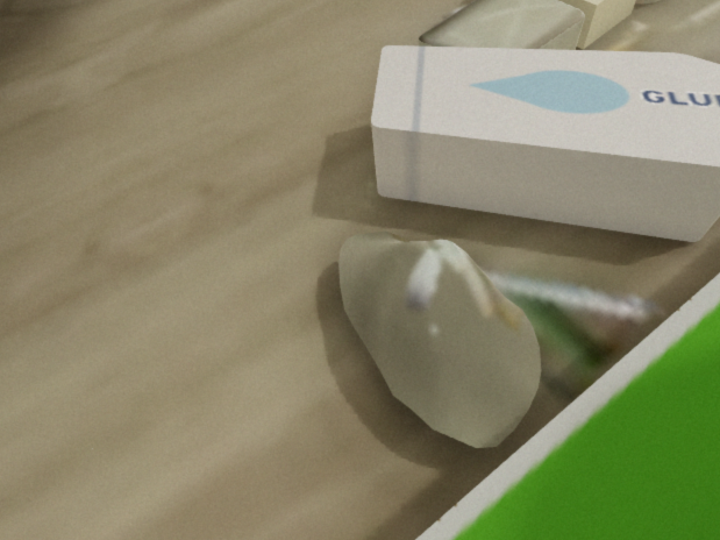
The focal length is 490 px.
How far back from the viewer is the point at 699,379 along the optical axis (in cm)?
8.4

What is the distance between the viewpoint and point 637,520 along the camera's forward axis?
0.07 m

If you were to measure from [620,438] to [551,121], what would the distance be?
0.09 metres

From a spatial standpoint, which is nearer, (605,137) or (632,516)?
(632,516)

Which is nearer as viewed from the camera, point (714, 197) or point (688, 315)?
point (688, 315)

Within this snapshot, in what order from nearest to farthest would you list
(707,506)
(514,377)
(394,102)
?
(707,506) → (514,377) → (394,102)

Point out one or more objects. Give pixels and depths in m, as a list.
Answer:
- white glue box (593, 150): 0.125 m

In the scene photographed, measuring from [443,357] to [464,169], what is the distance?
0.06 m

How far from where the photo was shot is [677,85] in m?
0.14

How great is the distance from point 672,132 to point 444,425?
0.313 ft

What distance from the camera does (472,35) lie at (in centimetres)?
17.6

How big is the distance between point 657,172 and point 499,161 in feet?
0.13

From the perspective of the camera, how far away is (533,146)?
5.07 inches

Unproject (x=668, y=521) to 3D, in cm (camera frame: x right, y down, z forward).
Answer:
(4.6, 3.8, 7.3)

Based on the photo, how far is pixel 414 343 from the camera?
0.11 m

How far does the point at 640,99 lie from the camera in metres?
0.13

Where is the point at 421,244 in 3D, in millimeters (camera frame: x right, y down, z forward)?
(16, -6, 124)

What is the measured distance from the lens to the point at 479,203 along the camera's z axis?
0.500 feet
